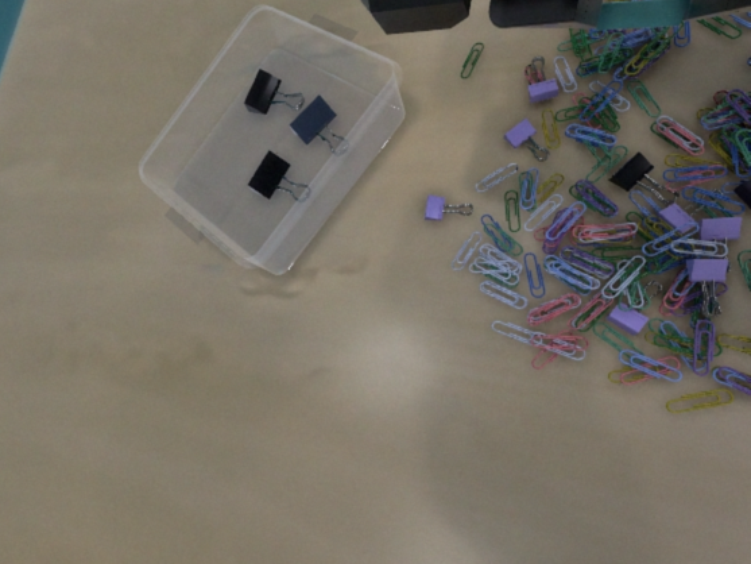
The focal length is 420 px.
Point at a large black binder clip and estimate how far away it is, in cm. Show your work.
Pixel: (262, 88)
Endpoints: (250, 88), (295, 110)
Size in the image = √((295 − 250)² + (110 − 88)²) = 50 px
Real size ≈ 4.3 cm
Depth = focal length × real size / size in the image = 420 × 4.3 / 50 = 36.1 cm
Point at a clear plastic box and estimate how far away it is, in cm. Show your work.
Pixel: (268, 234)
Endpoints: (192, 240), (354, 29)
Size in the image = √((354 − 192)² + (240 − 29)²) = 266 px
Real size ≈ 18.9 cm
Depth = focal length × real size / size in the image = 420 × 18.9 / 266 = 29.8 cm
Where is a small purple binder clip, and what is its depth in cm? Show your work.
Pixel: (432, 208)
Endpoints: (426, 206), (471, 214)
Size in the image = √((471 − 426)² + (214 − 206)²) = 46 px
Real size ≈ 3.0 cm
Depth = focal length × real size / size in the image = 420 × 3.0 / 46 = 27.4 cm
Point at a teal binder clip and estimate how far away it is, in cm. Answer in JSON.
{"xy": [635, 18], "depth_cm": 18.6}
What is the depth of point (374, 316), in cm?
28.6
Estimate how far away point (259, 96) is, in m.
0.347
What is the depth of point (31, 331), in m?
0.403
